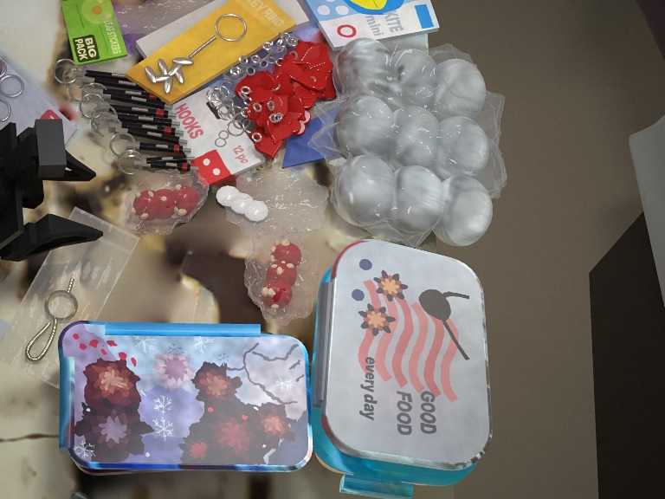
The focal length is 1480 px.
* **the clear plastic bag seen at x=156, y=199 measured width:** 5 cm
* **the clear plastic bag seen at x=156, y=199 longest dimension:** 9 cm
